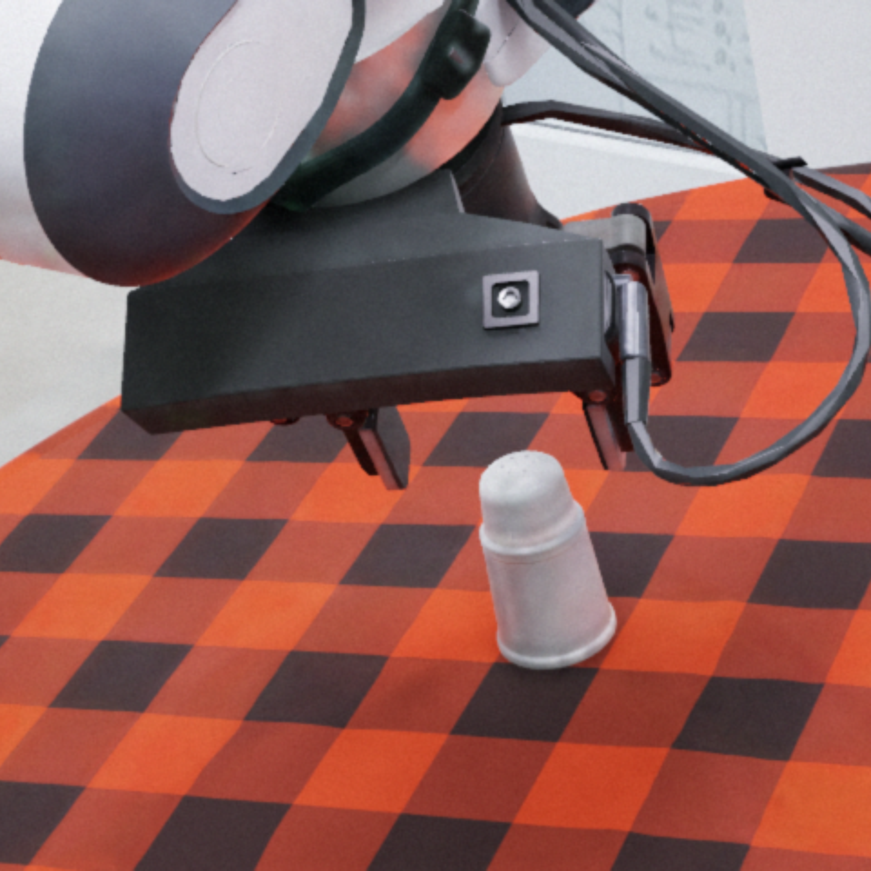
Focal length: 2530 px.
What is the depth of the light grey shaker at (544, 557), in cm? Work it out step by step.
Real size ≈ 7.8 cm
Endpoints: (526, 451), (563, 667)
Size in the image = sqrt((563 - 526)^2 + (667 - 451)^2) = 219 px
Depth = focal length * real size / size in the image = 2530 * 7.8 / 219 = 90.1 cm
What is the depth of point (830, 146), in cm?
201.2
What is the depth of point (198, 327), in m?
0.67
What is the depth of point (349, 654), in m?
0.92
